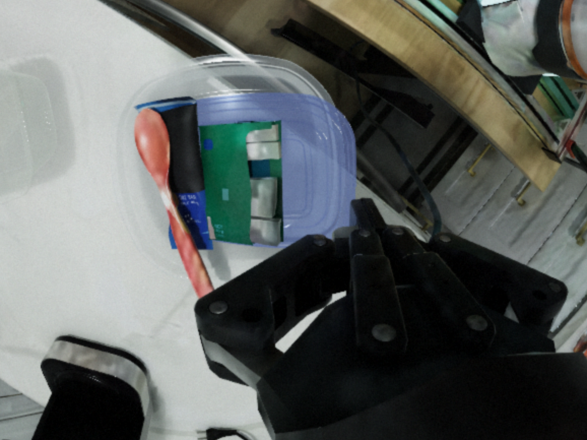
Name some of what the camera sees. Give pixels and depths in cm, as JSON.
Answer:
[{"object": "green packet", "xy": [252, 208], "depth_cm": 23.2}, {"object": "red spoon", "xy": [155, 151], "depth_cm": 21.7}]

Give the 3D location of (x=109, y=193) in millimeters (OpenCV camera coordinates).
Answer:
(-169, -24, 264)

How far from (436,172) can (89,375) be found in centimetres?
133.8

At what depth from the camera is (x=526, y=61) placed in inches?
12.30

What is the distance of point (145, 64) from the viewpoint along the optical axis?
0.729ft

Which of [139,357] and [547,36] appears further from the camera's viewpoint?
[139,357]

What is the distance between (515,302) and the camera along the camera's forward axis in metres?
0.088

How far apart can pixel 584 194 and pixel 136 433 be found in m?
1.034

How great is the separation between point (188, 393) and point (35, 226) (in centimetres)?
29.2

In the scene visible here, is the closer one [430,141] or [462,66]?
[462,66]

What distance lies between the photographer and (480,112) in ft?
1.488

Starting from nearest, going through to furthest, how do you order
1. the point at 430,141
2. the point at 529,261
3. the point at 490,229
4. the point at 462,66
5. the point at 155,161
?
the point at 155,161 < the point at 462,66 < the point at 529,261 < the point at 490,229 < the point at 430,141

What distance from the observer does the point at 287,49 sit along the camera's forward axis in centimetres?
102.6

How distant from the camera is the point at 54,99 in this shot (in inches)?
8.69

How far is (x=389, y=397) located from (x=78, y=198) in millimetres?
308

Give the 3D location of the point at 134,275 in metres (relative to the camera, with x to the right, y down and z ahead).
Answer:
(-0.163, 0.058, 0.303)

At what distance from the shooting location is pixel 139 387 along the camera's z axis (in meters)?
0.325

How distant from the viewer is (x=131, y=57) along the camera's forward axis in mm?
218
